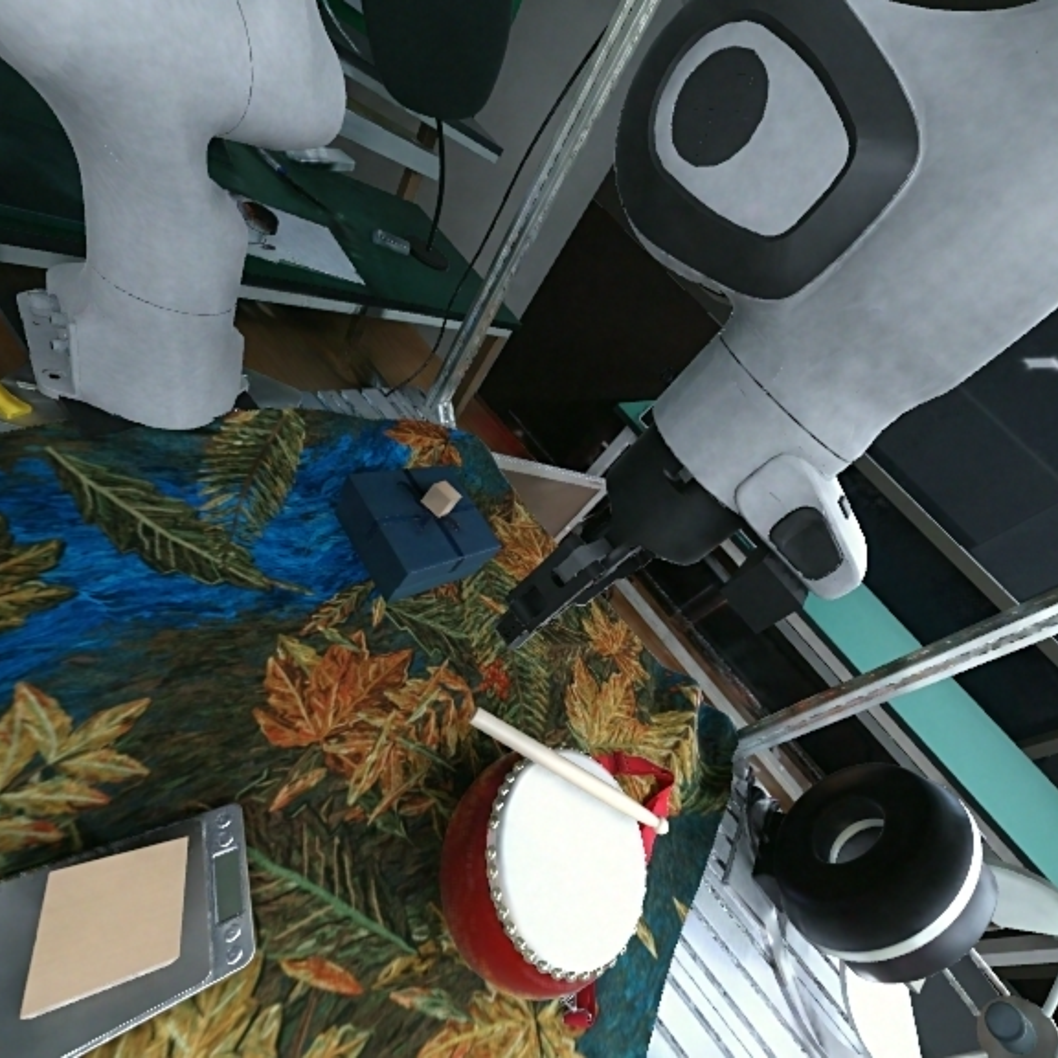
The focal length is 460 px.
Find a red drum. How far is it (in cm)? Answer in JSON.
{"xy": [515, 882], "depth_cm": 34.9}
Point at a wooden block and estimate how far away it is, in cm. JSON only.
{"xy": [98, 948], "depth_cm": 24.7}
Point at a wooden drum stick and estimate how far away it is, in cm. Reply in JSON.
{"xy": [502, 733], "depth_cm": 40.1}
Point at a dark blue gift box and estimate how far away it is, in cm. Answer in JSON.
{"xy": [344, 515], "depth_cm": 57.6}
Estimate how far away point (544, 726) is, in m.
0.578
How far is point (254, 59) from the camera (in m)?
0.335
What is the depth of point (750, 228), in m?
0.162
